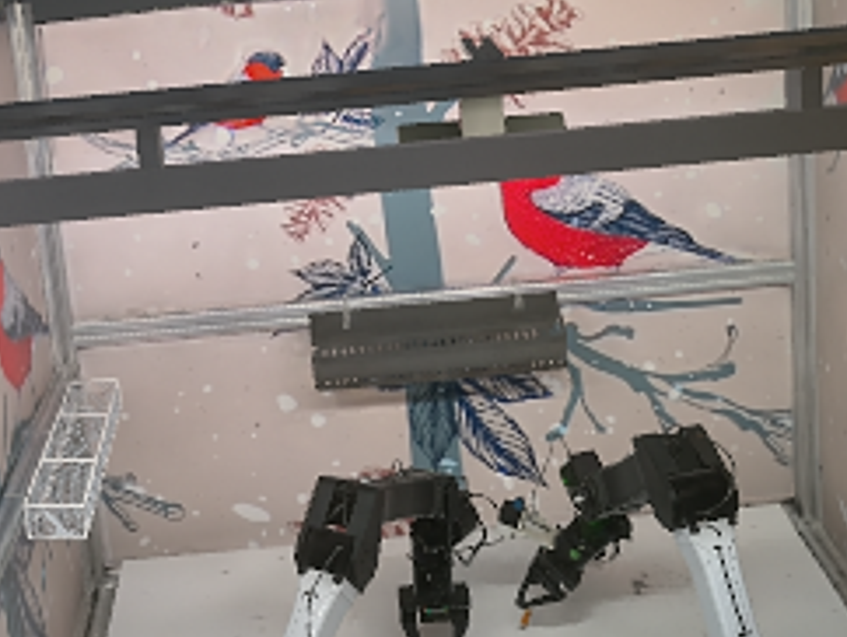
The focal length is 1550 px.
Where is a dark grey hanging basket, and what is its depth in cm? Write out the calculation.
Position in the image: (351, 334)
Endpoints: (312, 345), (563, 322)
Span in pixels = √((563 − 312)² + (345 − 322)²) = 252 px
Real span ≈ 40.6 cm
Depth = focal length × real span / span in pixels = 1550 × 40.6 / 252 = 249.7 cm
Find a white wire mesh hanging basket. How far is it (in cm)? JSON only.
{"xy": [106, 439], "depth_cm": 227.5}
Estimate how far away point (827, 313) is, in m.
2.42
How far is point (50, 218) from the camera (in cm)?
141.3
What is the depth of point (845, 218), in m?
2.27
